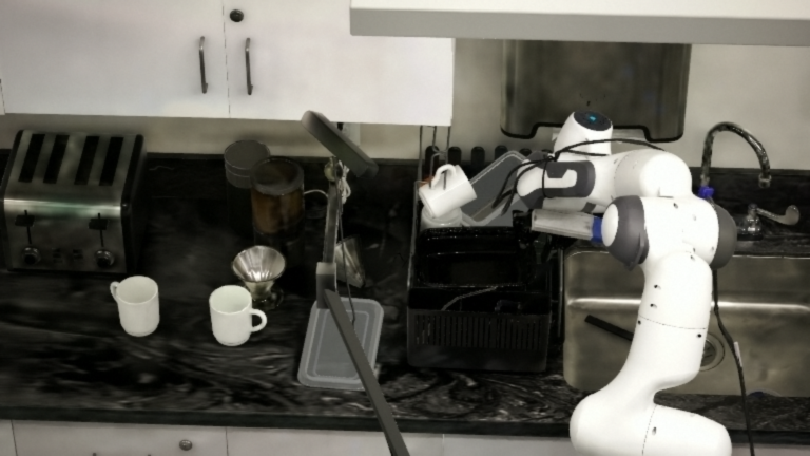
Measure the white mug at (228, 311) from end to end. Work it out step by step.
True size ≈ 11.1 cm
Edges: (214, 290), (248, 338)
Apparent size = sqrt((248 - 214)^2 + (338 - 290)^2) = 59 px
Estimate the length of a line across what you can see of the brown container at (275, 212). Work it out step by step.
True size ≈ 10.1 cm
Edges: (252, 213), (304, 211)
Apparent size = sqrt((304 - 252)^2 + (213 - 211)^2) = 52 px
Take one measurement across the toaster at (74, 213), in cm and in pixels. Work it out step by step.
True size ≈ 27.8 cm
Edges: (72, 274), (78, 132)
Apparent size = sqrt((78 - 72)^2 + (274 - 132)^2) = 142 px
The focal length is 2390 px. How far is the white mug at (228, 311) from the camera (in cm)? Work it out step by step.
Depth = focal length * true size / apparent size = 2390 * 11.1 / 59 = 449.6 cm
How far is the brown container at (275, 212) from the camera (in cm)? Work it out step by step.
Depth = focal length * true size / apparent size = 2390 * 10.1 / 52 = 464.2 cm
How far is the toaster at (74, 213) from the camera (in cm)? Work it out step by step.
Depth = focal length * true size / apparent size = 2390 * 27.8 / 142 = 467.9 cm
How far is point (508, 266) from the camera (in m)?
4.465
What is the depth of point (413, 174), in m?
4.742
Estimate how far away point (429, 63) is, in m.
4.168
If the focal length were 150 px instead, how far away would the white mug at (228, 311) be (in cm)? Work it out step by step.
Depth = focal length * true size / apparent size = 150 * 11.1 / 59 = 28.2 cm
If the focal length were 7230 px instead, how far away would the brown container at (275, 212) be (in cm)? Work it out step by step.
Depth = focal length * true size / apparent size = 7230 * 10.1 / 52 = 1404.3 cm
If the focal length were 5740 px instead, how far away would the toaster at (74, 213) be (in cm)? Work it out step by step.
Depth = focal length * true size / apparent size = 5740 * 27.8 / 142 = 1123.7 cm
